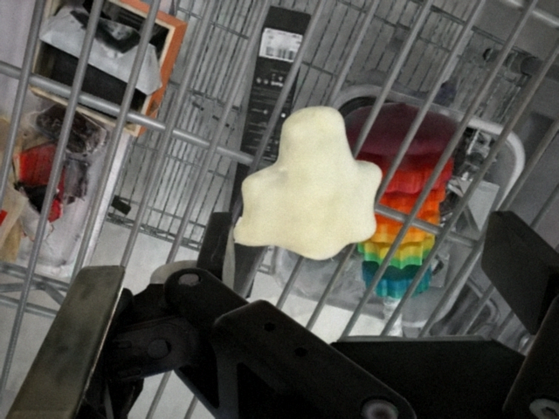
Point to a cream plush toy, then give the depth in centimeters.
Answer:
[299, 216], 19.4 centimeters

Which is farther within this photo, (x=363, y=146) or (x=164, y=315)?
(x=363, y=146)

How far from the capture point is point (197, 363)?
120mm

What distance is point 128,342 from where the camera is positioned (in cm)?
11.0

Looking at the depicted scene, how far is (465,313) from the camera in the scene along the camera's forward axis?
2.745ft

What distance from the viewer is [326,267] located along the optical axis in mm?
807

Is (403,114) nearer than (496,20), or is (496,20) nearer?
(403,114)

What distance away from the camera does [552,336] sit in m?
0.090

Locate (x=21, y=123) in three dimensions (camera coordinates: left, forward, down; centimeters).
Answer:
(32.6, 61.6, -10.9)

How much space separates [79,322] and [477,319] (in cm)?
81.4

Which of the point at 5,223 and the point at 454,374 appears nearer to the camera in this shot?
the point at 454,374

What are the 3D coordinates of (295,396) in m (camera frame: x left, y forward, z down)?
(-0.003, 0.080, 0.031)

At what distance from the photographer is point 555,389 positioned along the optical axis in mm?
78

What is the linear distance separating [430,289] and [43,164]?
63.8 centimetres

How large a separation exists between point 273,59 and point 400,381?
605mm

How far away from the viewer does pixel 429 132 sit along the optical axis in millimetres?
577

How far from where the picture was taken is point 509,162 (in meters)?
0.726

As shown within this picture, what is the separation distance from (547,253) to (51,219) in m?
0.636
